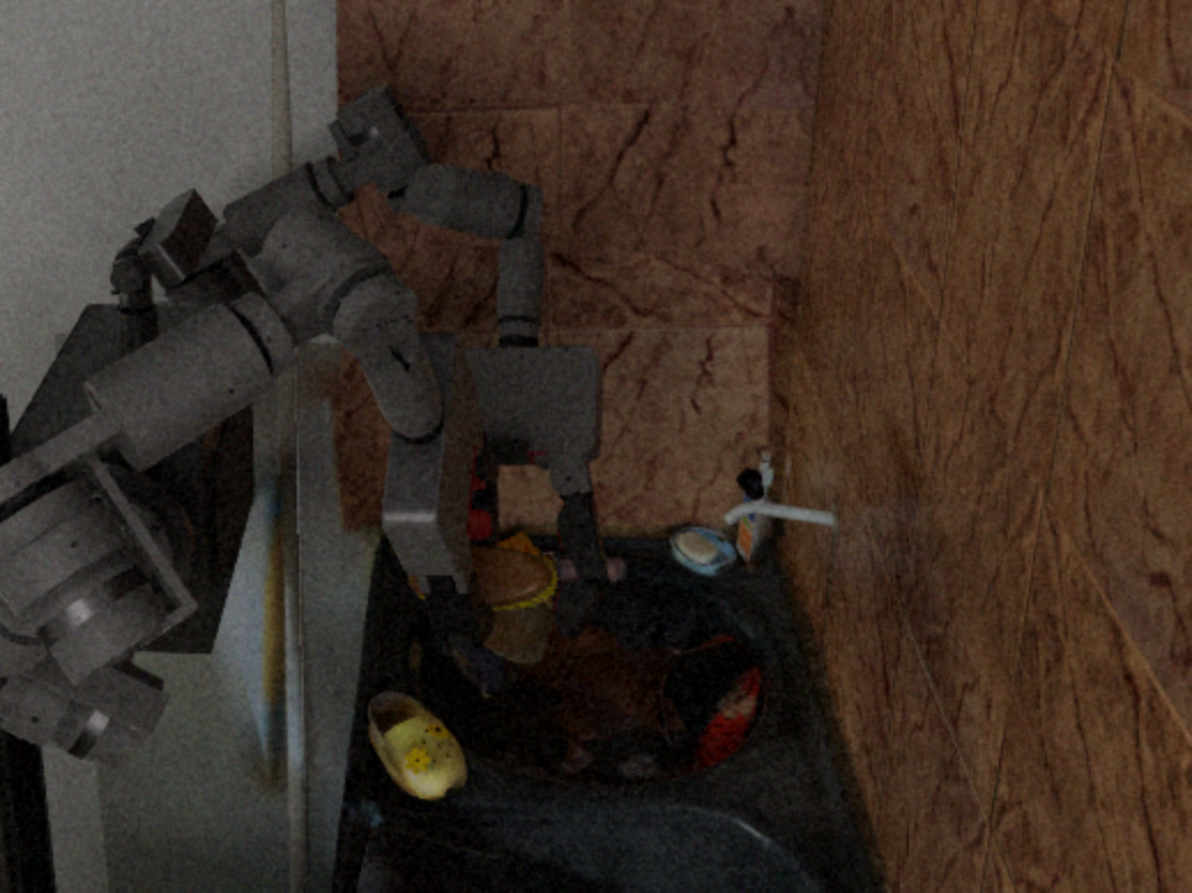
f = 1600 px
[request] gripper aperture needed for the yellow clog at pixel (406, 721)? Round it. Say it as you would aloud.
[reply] Eight centimetres
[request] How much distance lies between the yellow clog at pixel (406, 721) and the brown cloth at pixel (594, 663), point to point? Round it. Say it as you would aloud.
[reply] Thirty-nine centimetres
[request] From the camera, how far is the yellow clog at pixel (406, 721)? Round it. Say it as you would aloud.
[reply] One hundred eighty-seven centimetres
